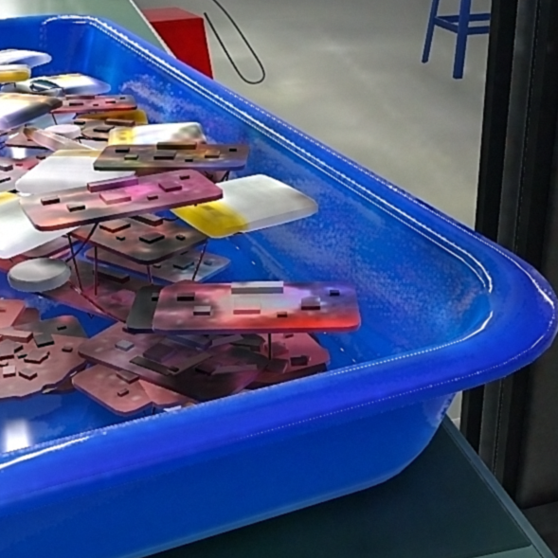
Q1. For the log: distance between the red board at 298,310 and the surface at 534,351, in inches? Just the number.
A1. 1.6

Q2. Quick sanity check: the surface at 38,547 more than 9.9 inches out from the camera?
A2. No

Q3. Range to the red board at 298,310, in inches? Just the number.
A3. 5.8

